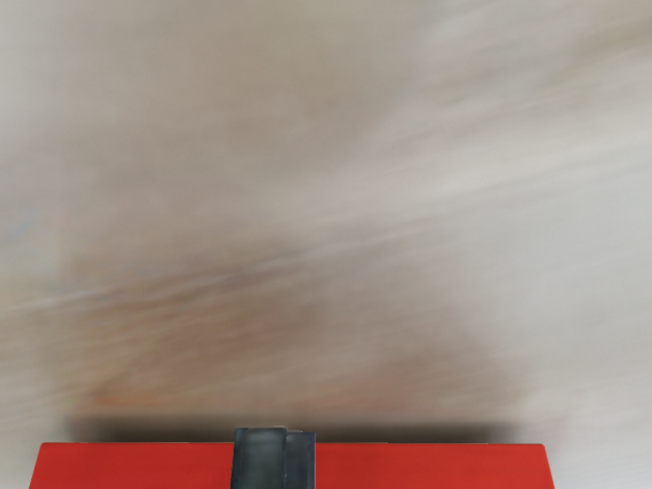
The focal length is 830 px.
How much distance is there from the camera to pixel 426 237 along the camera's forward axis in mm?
158

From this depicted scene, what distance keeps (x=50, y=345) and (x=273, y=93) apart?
0.264 feet

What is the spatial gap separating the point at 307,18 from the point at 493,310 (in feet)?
0.249

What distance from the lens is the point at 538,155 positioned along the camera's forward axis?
0.145 m

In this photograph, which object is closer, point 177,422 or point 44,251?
point 44,251

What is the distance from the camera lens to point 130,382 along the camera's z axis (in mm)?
187

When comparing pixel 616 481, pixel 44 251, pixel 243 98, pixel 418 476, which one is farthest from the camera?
pixel 616 481

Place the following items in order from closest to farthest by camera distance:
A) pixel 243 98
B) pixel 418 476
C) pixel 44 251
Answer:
pixel 243 98 → pixel 44 251 → pixel 418 476

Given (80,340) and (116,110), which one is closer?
(116,110)

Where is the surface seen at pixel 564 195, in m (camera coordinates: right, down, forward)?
(0.043, -0.009, 0.152)

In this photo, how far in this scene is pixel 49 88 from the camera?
134 millimetres

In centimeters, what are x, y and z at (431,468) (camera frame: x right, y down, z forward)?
(2.3, 4.9, 18.4)

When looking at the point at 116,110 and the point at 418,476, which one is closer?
the point at 116,110

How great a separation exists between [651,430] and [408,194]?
0.097 meters

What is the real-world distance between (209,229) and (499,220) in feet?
0.178

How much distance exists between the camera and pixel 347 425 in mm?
199

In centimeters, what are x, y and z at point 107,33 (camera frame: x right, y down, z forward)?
(-3.4, -3.3, 12.8)

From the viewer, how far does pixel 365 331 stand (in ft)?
0.579

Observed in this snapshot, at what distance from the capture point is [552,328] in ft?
0.579

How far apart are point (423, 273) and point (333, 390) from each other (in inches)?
1.63

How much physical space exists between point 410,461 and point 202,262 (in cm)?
6.6

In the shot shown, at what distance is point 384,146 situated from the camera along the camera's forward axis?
0.471 feet

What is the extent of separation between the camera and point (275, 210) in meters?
0.153
